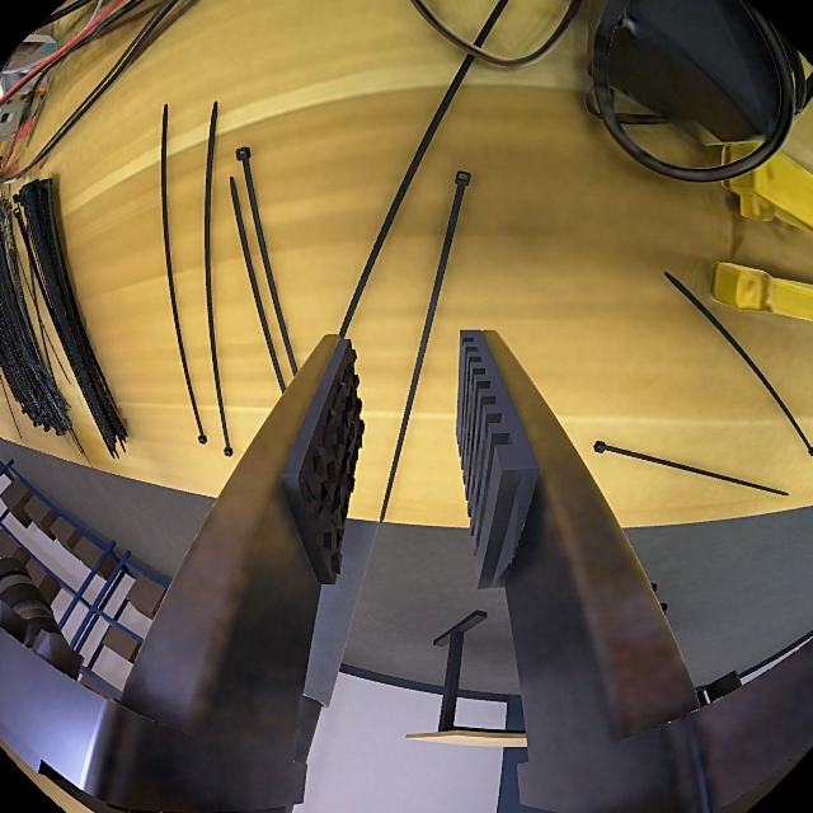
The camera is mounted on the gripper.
Of point <516, 220> and the black power adapter seen at <653, 74>, the fingers are closer to point <516, 220>.
Of point <724, 259> and the black zip tie seen at <413, 164>, the fingers are closer to the black zip tie seen at <413, 164>.
The z-distance from the camera to point <62, 322> is 16.0 cm.
Relative to the end effector, point <62, 322> falls on the left.
